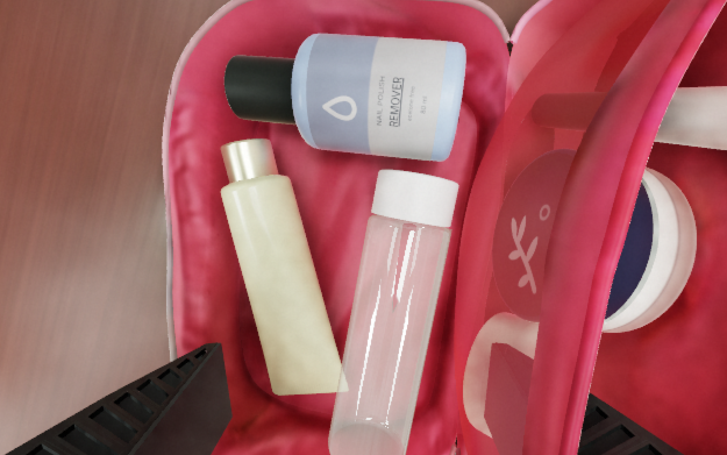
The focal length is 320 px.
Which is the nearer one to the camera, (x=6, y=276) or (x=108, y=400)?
(x=108, y=400)

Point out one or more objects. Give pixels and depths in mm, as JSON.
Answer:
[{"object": "beige squeeze tube", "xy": [299, 301], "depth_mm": 151}, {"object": "clear bottle", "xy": [380, 378], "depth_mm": 126}, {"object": "round cream jar", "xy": [675, 208], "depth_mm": 75}, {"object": "blue bottle", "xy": [351, 76], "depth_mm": 112}]

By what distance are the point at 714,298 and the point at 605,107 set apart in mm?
55

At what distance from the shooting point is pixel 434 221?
122 mm

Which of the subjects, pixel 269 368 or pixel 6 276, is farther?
pixel 6 276

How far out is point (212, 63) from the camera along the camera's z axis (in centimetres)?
13.9

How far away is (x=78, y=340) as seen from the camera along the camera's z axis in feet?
0.659

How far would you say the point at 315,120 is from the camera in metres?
0.121

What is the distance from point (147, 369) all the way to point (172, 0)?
208 mm

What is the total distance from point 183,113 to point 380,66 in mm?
88

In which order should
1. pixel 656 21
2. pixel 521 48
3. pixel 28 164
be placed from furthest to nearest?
pixel 28 164, pixel 521 48, pixel 656 21

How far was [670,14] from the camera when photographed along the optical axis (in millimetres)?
58

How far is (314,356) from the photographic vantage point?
161mm

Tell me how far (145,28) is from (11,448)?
0.276 metres

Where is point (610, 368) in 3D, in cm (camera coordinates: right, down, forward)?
(8.1, 4.6, 9.9)

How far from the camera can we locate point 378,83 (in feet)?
0.362

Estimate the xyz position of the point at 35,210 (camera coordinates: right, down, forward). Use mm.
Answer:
(-194, -11, 200)

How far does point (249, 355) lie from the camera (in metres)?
0.177
